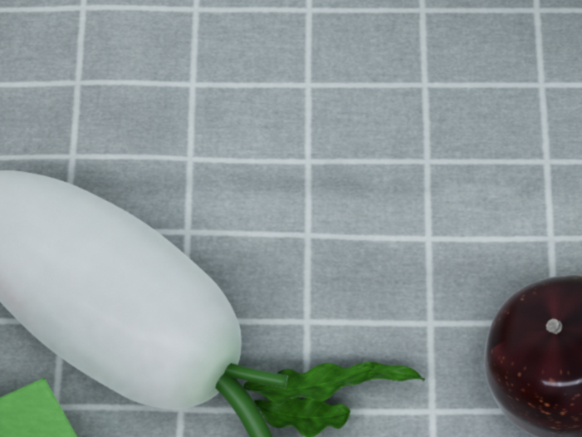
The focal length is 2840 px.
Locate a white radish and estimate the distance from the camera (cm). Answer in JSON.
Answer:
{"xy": [168, 338], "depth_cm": 103.0}

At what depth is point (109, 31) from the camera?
3.835 ft

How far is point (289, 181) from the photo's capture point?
112.8cm

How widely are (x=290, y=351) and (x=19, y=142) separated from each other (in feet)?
0.479

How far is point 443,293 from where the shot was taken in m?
1.099

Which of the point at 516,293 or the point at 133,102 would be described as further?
the point at 133,102

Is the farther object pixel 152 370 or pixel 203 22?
pixel 203 22

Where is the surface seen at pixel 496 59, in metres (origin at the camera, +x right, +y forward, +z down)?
(0.084, 1.159, -0.065)

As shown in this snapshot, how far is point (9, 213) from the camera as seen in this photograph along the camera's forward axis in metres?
1.059

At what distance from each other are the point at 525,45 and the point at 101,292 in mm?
230

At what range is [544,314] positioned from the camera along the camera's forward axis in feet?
3.378

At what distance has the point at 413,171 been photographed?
1.130 meters

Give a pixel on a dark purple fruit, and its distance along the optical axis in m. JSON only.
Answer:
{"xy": [550, 379], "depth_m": 1.020}

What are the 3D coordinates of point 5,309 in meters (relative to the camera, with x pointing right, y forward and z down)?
(-0.110, 1.099, 0.035)

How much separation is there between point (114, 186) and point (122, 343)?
0.108 meters

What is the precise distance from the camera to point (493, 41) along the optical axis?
1164 mm

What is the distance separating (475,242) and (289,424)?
4.60 inches

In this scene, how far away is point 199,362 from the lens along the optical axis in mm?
1034
